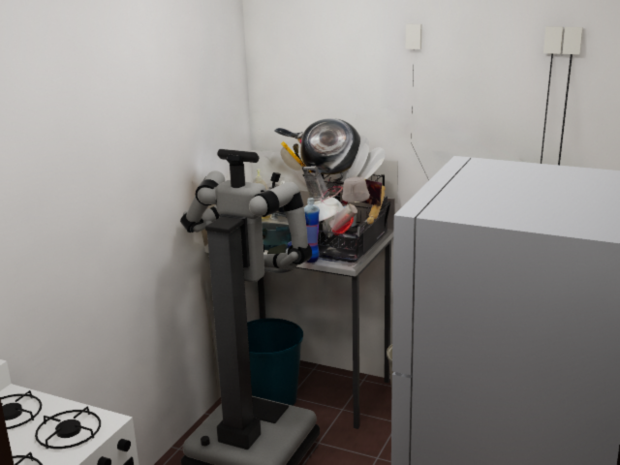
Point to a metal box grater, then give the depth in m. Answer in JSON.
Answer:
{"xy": [317, 180], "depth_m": 3.573}

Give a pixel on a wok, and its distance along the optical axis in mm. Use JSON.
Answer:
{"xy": [321, 141], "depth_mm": 3583}

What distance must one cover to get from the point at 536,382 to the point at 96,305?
70.95 inches

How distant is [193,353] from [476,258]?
2.163 metres

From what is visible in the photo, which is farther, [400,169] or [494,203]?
[400,169]

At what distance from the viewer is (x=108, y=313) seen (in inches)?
124.11

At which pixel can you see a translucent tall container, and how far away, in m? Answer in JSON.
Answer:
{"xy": [342, 218], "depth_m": 3.522}

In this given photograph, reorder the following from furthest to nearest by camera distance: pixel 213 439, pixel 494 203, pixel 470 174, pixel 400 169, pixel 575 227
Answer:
pixel 400 169
pixel 213 439
pixel 470 174
pixel 494 203
pixel 575 227

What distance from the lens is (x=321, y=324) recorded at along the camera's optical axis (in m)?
4.281

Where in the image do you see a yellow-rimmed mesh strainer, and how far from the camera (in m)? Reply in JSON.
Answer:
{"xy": [287, 159], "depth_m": 3.659}

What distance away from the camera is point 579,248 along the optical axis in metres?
1.827

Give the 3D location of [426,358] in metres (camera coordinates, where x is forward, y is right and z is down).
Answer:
(2.112, 0.321, 0.347)

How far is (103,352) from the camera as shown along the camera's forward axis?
3149mm

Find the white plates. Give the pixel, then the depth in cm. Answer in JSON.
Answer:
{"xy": [365, 142], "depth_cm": 358.3}

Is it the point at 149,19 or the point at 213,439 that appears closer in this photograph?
the point at 149,19

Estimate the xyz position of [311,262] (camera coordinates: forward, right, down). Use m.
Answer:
(3.522, 0.007, 0.135)

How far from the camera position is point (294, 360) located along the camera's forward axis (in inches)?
152.48

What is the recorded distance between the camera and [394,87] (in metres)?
3.645

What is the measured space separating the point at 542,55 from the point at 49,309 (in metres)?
2.281

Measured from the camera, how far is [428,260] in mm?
2006

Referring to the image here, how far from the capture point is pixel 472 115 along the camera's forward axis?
353.8 centimetres

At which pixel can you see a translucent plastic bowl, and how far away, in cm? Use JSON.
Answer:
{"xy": [356, 193], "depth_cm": 348.5}

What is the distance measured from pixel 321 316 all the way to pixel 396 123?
1192mm
